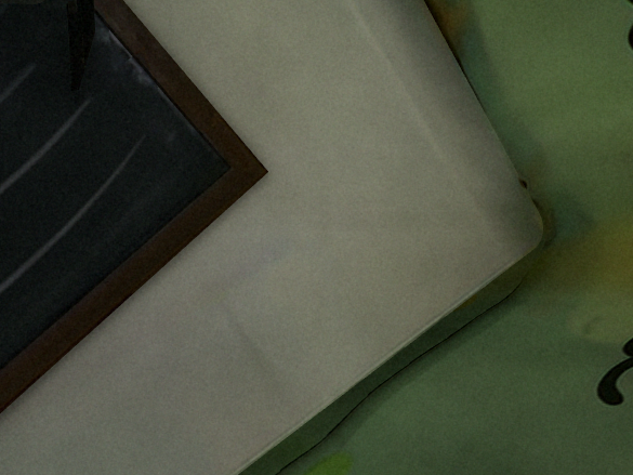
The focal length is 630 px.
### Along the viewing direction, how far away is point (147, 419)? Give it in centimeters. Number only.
48.5

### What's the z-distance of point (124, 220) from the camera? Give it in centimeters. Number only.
49.3

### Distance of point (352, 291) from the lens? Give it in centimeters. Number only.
56.8

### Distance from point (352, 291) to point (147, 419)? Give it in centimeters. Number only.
20.9

